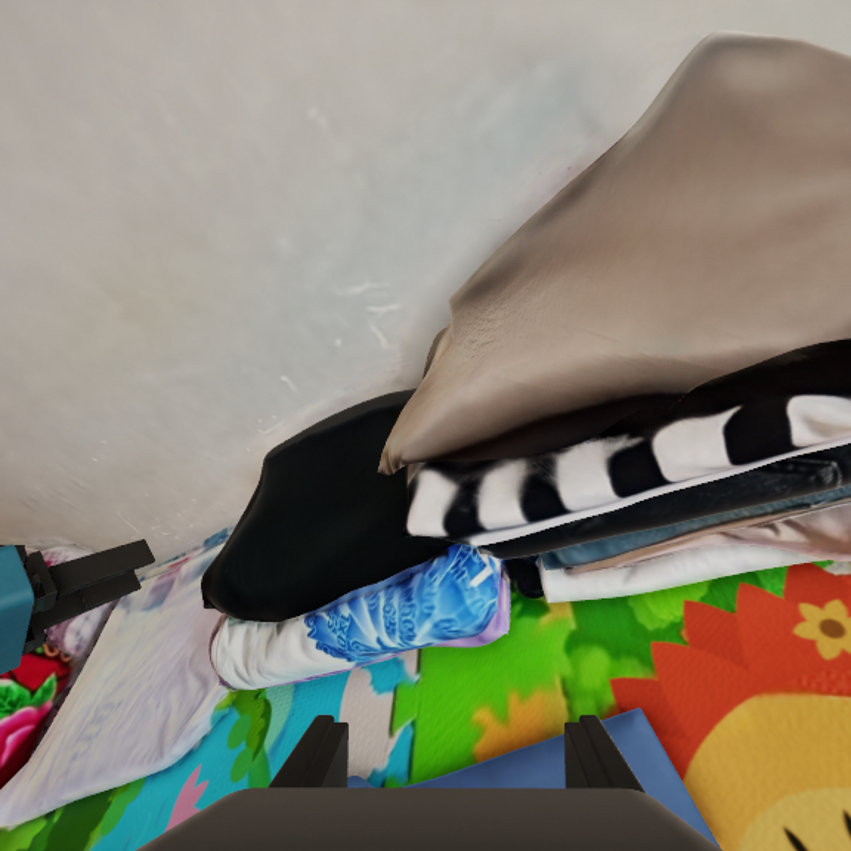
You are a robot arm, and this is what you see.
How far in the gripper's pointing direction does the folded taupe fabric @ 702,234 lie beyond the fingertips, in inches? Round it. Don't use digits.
Five inches.
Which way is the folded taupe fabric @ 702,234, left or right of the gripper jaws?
Right.
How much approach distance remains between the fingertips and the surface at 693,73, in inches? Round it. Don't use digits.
Seven inches.
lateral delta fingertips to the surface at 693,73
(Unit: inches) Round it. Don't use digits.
Right by six inches.
